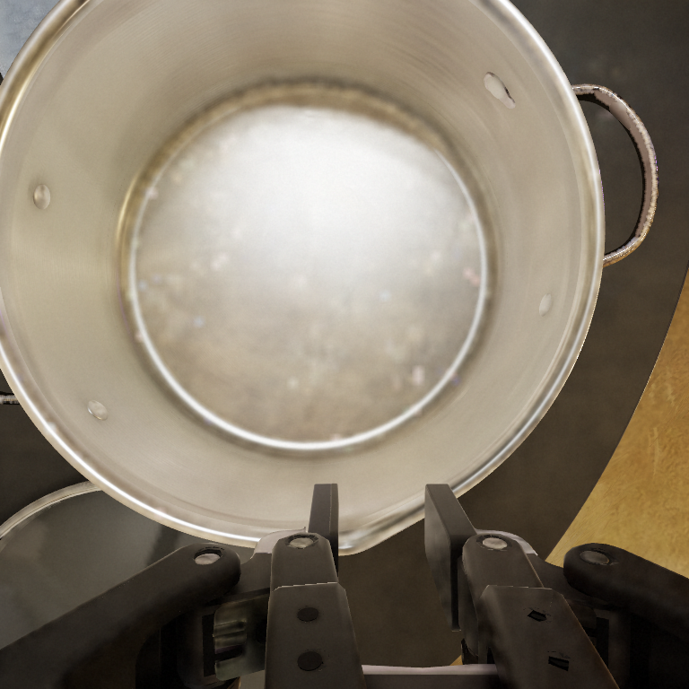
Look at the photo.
[INFO] point (x=128, y=87) z-depth (mm): 235
[INFO] point (x=475, y=420) z-depth (mm): 230
[INFO] point (x=371, y=96) z-depth (mm): 285
[INFO] point (x=249, y=434) z-depth (mm): 296
[INFO] point (x=479, y=436) z-depth (mm): 211
[INFO] point (x=416, y=630) z-depth (mm): 306
[INFO] point (x=115, y=636) depth (mm): 68
